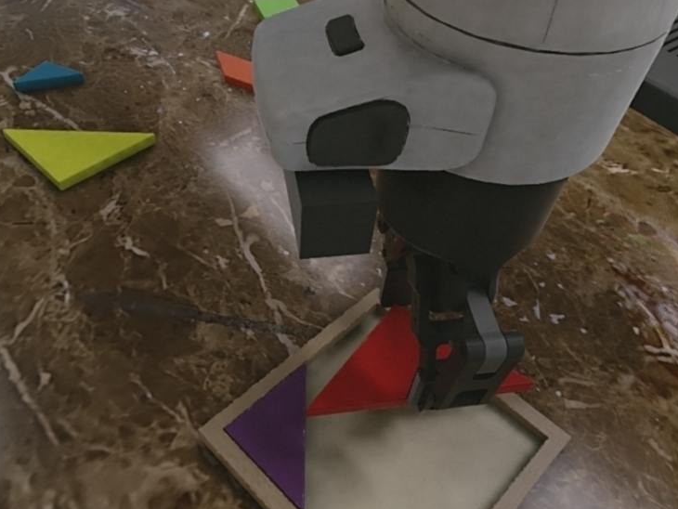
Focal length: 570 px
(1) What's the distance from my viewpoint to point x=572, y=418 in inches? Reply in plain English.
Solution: 14.2 in from the camera.
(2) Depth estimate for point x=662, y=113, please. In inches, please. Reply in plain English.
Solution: The depth is 33.0 in.
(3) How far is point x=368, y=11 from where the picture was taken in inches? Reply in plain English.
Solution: About 7.7 in from the camera.
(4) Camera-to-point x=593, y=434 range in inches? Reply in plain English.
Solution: 14.0 in, roughly.
